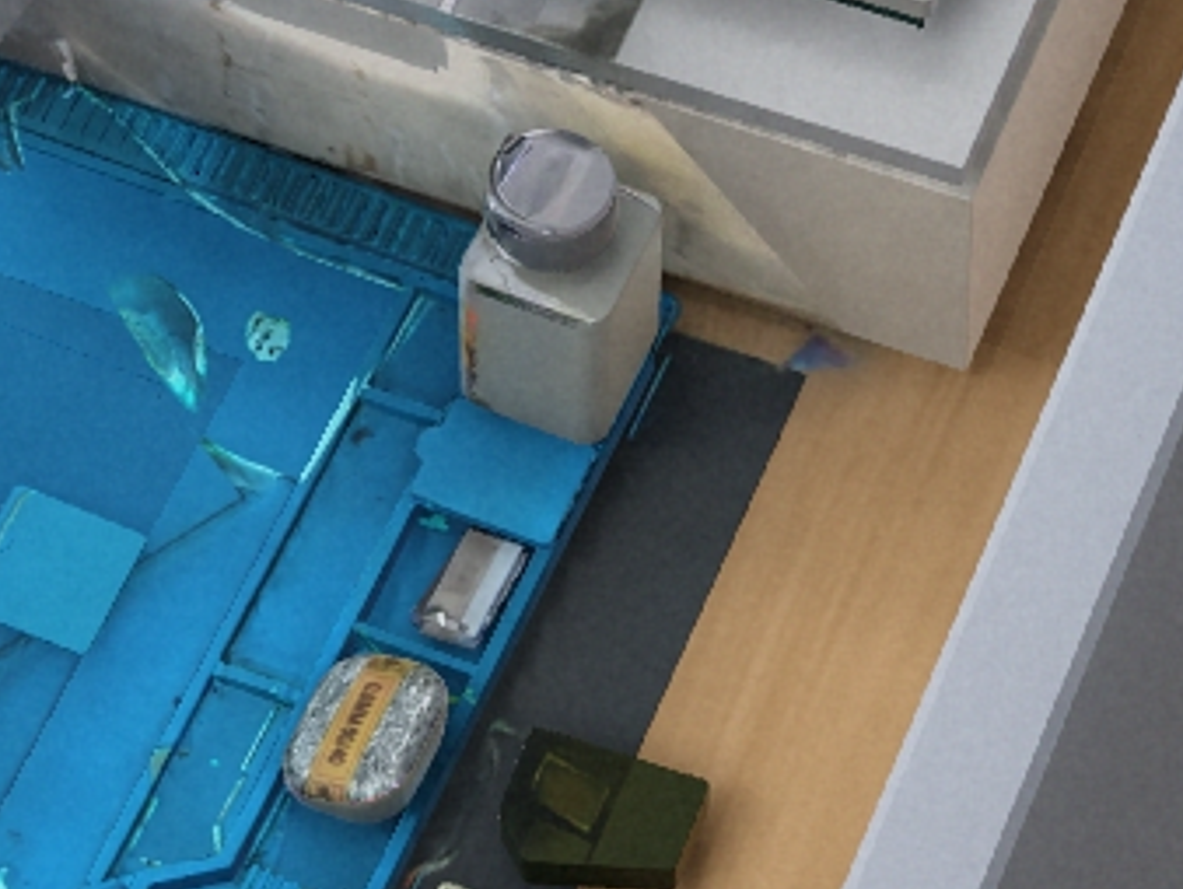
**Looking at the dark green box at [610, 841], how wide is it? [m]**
0.06 m

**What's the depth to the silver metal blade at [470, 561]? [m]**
1.90 m

